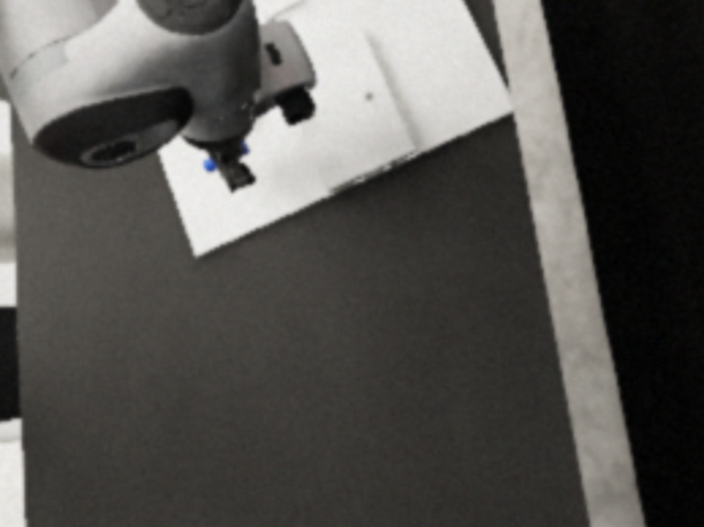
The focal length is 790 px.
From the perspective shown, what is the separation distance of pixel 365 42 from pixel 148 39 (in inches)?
15.49

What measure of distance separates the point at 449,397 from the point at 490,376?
0.047 m

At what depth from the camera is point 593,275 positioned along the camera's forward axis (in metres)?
1.707

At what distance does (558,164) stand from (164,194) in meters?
1.071

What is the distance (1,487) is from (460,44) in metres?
1.677

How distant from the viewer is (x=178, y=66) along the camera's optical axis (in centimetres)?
50.8

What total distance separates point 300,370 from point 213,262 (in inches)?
6.03

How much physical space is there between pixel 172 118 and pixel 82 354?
46.6 centimetres

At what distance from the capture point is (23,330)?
0.936 meters

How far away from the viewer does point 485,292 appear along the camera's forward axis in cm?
82.2

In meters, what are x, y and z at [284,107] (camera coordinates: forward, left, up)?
(0.667, 0.058, 0.136)

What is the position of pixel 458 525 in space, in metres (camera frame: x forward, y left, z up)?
(0.820, -0.104, -0.249)

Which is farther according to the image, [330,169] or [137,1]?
[330,169]

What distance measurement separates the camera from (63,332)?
0.925 meters

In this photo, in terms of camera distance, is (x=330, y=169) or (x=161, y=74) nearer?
(x=161, y=74)

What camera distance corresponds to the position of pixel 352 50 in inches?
33.20

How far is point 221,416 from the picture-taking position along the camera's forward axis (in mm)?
879

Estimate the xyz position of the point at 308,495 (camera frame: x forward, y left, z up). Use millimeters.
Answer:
(854, 44, -231)

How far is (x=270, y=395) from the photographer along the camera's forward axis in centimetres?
86.8

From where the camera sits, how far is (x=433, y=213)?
2.746ft
